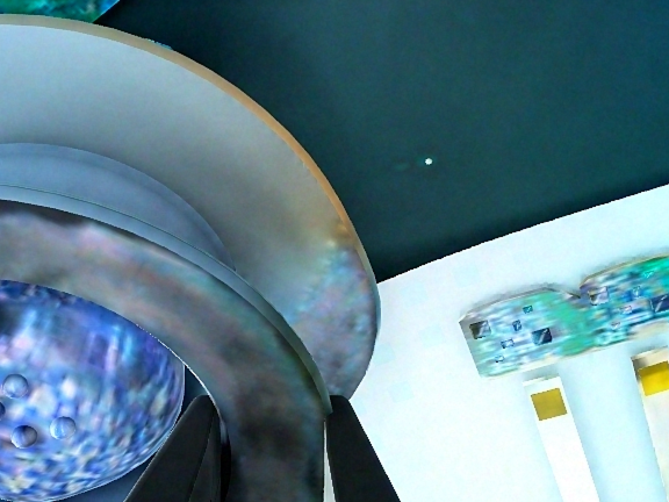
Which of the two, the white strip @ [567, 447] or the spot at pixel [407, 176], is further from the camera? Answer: white strip @ [567, 447]
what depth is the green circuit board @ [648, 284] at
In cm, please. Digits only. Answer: 23.4
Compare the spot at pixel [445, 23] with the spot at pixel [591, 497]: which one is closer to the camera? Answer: spot at pixel [445, 23]
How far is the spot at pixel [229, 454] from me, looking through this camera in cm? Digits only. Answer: 14.4
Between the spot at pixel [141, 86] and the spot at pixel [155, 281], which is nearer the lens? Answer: spot at pixel [155, 281]
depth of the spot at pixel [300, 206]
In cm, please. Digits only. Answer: 16.0
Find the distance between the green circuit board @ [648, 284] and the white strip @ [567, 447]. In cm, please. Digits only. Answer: 5.4
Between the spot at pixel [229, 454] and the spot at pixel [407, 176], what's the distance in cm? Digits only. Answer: 9.4
